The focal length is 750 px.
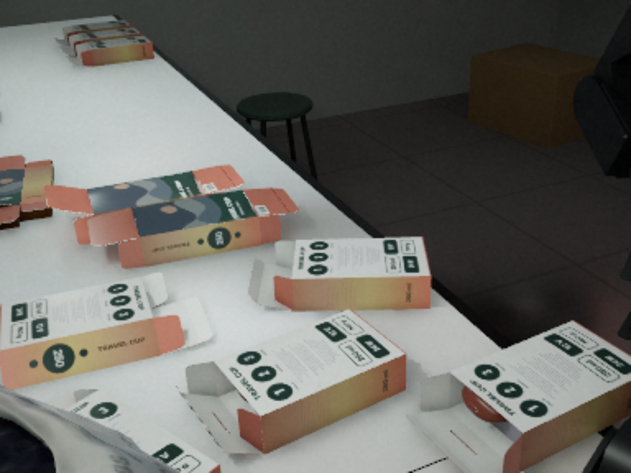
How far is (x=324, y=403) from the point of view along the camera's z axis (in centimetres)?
81.8

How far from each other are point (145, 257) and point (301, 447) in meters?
0.484

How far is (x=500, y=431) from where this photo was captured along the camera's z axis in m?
0.811

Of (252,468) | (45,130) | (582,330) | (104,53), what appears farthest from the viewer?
(104,53)

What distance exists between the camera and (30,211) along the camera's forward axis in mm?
1346

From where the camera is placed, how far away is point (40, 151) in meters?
1.675

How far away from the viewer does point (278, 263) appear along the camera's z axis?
1.151 m

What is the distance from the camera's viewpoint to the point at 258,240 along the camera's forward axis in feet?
4.018

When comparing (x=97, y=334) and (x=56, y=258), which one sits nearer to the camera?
(x=97, y=334)

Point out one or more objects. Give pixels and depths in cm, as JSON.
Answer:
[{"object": "open travel cup carton", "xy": [171, 232], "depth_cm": 116.9}]

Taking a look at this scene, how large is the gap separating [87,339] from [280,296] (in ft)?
0.858

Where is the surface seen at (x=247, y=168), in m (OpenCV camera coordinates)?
(-0.140, -0.140, 1.539)

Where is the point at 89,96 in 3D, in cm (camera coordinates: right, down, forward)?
(-61.8, -38.5, 206.2)

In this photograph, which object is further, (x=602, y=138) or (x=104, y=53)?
(x=104, y=53)

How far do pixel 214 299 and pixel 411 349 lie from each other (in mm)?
303

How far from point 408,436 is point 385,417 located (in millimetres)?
38

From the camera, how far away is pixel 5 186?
1446mm

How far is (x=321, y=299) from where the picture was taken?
1.037 metres
